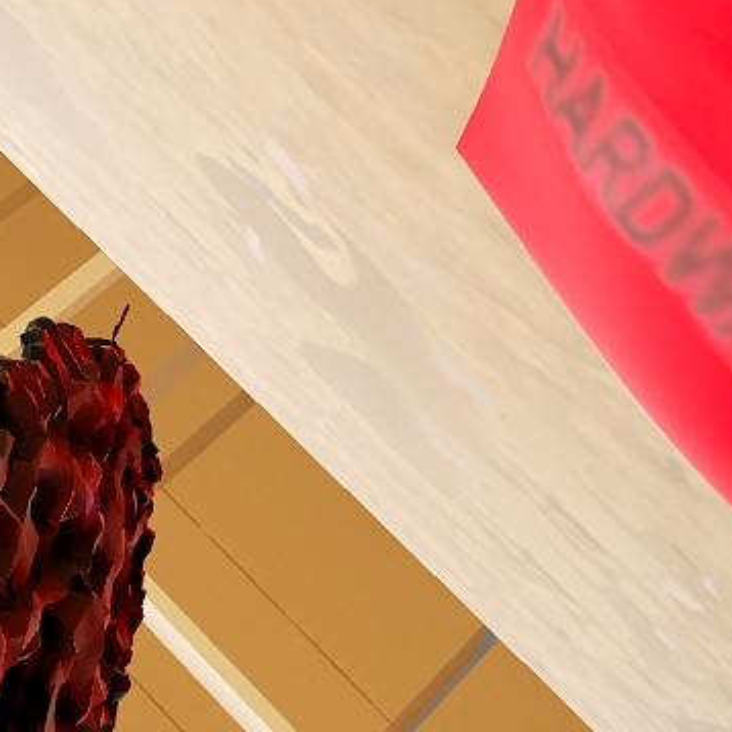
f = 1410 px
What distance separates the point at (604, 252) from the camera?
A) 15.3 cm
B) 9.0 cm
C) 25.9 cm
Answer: C
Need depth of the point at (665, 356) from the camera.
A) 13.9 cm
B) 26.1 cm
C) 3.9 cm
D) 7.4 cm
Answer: B
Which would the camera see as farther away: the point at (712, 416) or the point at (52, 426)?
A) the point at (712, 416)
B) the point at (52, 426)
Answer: A
